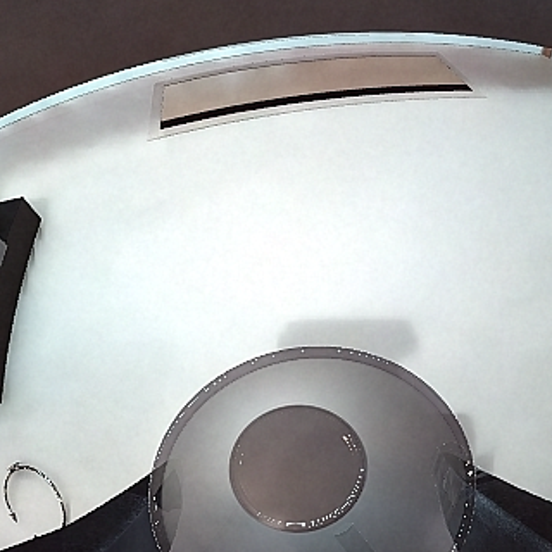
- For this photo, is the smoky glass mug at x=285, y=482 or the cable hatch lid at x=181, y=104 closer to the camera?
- the smoky glass mug
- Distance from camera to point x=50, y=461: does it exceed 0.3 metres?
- no
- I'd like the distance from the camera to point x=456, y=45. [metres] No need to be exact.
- about 0.39 metres
